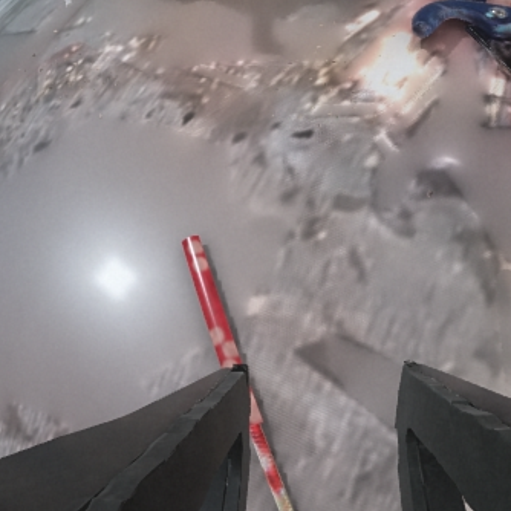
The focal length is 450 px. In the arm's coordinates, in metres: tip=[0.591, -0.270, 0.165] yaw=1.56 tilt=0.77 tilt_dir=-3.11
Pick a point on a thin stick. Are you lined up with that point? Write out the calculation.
Thin stick: at (256, 435)
Going straight down, the gripper lands at: (327, 424)
Error right in the picture ≈ -0.026 m
Error up in the picture ≈ -0.004 m
Picture right, in the arm's axes = (cos(yaw), sin(yaw)) = (cos(1.56), sin(1.56)) = (0.011, 1.000)
Picture up, in the arm's axes = (-sin(yaw), cos(yaw)) = (-1.000, 0.011)
Move = error right * picture right + error up * picture up = -0.026 * (0.011, 1.000) + (-0.004) * (-1.000, 0.011) = (0.004, -0.026) m
New position = tip + move = (0.591, -0.270) + (0.004, -0.026) = (0.595, -0.296) m
Distance to move = sqrt(0.004^2 + (-0.026)^2) = 0.026 m
Lined up (within 0.02 m)? 0.026 >= 0.02, so no
